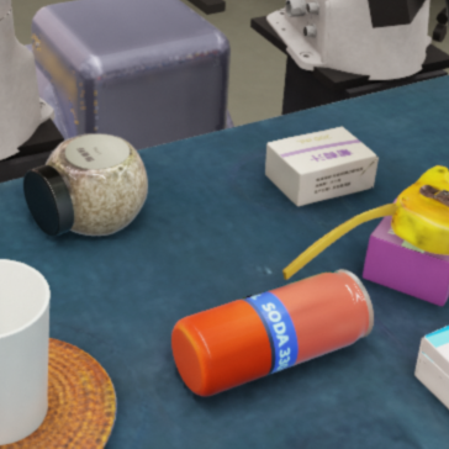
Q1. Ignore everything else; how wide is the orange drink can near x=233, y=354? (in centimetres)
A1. 5.6

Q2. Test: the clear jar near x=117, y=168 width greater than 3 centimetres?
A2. Yes.

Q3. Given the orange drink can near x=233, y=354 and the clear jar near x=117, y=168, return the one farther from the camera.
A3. clear jar

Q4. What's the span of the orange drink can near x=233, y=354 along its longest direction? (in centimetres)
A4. 15.2

